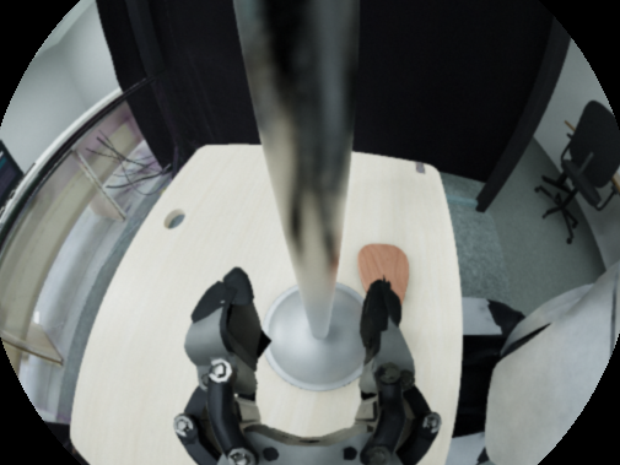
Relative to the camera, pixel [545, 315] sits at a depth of 0.14m.
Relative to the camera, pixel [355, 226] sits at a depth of 0.36m.
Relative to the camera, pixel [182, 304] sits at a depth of 0.29m.
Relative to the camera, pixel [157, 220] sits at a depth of 0.39m.
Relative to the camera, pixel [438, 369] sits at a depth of 0.22m.
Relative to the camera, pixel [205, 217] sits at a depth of 0.39m.
